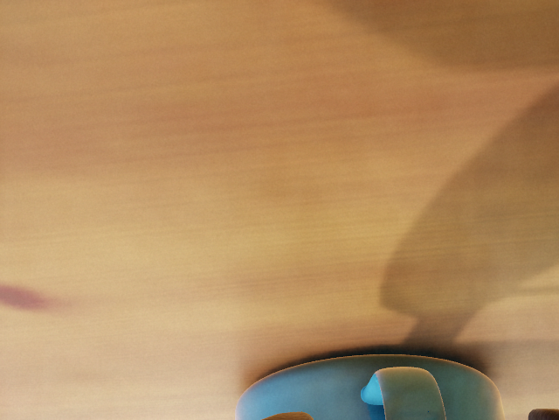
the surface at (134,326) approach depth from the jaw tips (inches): 0.8
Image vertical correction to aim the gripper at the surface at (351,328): up
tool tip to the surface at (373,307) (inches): 1.2
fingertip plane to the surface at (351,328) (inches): 0.9
